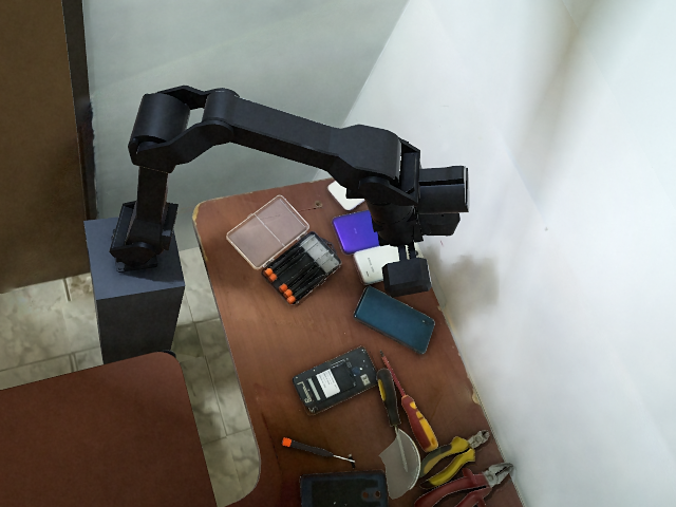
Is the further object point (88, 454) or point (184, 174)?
point (184, 174)

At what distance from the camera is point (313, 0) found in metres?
1.02

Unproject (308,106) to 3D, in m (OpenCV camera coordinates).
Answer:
(-0.060, -0.306, 1.327)

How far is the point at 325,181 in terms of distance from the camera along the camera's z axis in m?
1.22

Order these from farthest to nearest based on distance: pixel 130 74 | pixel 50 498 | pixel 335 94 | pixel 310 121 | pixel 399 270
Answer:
pixel 335 94, pixel 50 498, pixel 130 74, pixel 399 270, pixel 310 121

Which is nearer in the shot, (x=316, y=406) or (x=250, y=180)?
(x=316, y=406)

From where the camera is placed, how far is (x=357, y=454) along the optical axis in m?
1.03

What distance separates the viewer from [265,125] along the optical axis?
69.3 centimetres

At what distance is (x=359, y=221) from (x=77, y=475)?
2.227 ft

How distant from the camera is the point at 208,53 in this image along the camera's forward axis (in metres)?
1.05

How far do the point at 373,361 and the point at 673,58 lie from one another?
0.65 m

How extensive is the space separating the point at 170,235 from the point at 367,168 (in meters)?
0.35

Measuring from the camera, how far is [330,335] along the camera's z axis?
109.6 centimetres

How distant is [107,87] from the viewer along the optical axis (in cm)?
103.5

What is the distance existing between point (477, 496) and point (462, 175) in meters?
0.57

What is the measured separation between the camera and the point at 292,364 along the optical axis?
105.6cm

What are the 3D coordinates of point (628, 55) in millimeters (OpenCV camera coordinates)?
(334, -228, 733)
